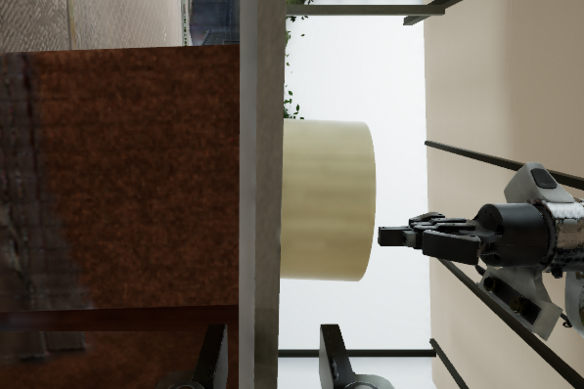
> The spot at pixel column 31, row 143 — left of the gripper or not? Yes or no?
yes
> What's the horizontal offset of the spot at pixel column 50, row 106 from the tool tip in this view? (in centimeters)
15.3 left
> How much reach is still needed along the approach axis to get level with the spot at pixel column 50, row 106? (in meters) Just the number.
0.156
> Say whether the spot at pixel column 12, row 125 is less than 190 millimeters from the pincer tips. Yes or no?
no
